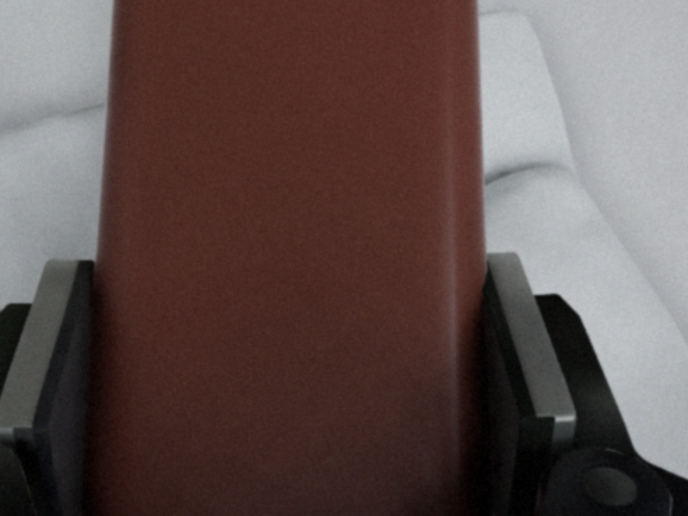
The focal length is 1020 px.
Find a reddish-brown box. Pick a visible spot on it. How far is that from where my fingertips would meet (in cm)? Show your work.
Where the fingertips would meet: at (287, 282), depth ≈ 15.3 cm
Reddish-brown box: at (358, 280), depth ≈ 13.4 cm
Ahead = object depth - fingertip depth = 13.4 - 15.3 = -1.9 cm
Right of the fingertips ≈ 0.9 cm
Down from the fingertips ≈ -0.2 cm
Total distance = √(ahead² + right² + down²) = √((-1.9)² + 0.9² + (-0.2)²) = 2.1 cm
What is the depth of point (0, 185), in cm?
24.2
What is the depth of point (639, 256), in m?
0.281
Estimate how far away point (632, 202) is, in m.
0.284
